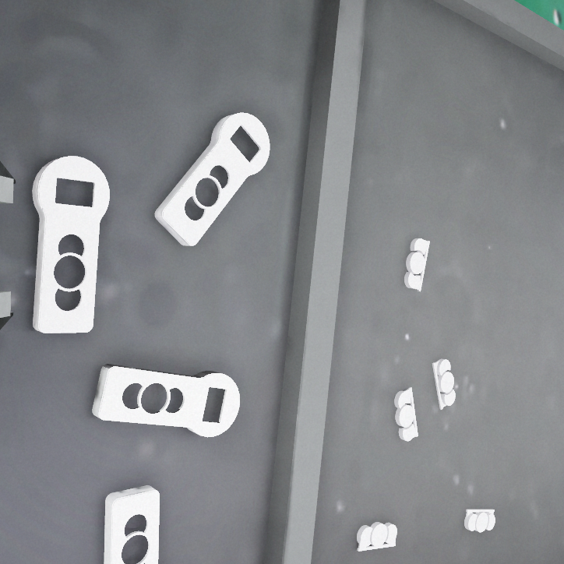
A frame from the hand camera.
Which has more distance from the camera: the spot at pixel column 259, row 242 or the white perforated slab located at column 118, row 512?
I think the spot at pixel column 259, row 242.
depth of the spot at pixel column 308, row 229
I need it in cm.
Around 27.3 cm.
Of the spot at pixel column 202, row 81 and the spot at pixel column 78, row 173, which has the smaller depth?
Going with the spot at pixel column 78, row 173.
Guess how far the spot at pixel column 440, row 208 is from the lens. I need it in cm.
Maybe 33.5 cm.
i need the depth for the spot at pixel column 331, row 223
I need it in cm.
27.4 cm or so.
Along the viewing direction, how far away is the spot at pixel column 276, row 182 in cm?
That's 26.8 cm.
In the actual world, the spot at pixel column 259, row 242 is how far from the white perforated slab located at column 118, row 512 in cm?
roughly 11.4 cm
